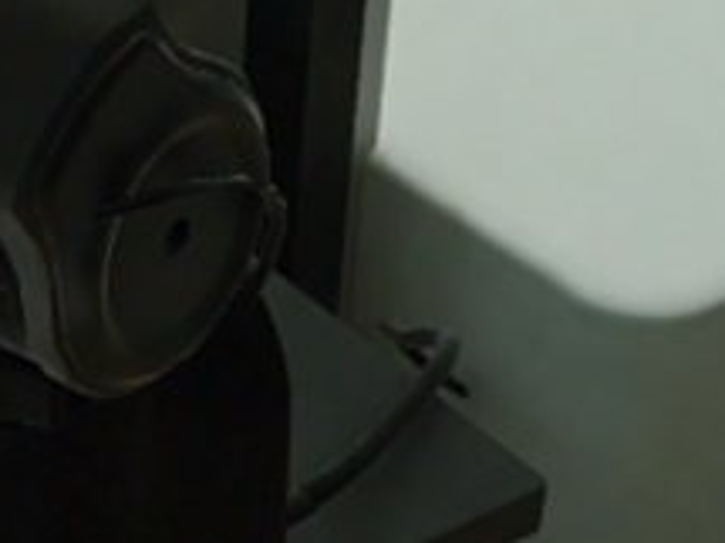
<question>does the spot at pixel (x=45, y=369) sit closer to the lens than the spot at pixel (x=382, y=119) does</question>
<answer>yes</answer>
<question>does the spot at pixel (x=204, y=537) sit closer to the lens than the spot at pixel (x=96, y=386) does</question>
<answer>no</answer>
<question>does the spot at pixel (x=133, y=25) sit closer to the lens than the spot at pixel (x=28, y=517) does</question>
<answer>yes</answer>
<question>Distance of the spot at pixel (x=173, y=153) from the lens?</question>
<answer>35.2 centimeters</answer>
<question>Find the distance between the spot at pixel (x=173, y=153) and the spot at pixel (x=133, y=25).</question>
<answer>2.8 centimeters</answer>
<question>Between the spot at pixel (x=96, y=386) and the spot at pixel (x=28, y=517), what's the distance?</question>
<answer>4.0 centimeters</answer>
